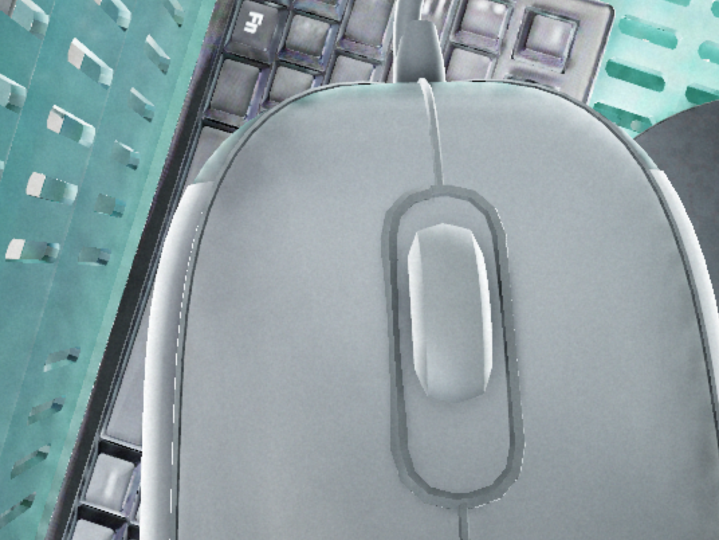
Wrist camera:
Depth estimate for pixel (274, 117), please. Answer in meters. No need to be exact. 0.10
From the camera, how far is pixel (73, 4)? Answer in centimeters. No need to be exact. 26
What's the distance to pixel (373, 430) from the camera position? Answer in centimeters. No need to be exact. 8
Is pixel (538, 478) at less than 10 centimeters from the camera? Yes
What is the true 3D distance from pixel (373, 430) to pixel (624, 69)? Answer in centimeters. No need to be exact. 60
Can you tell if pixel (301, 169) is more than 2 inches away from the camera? Yes
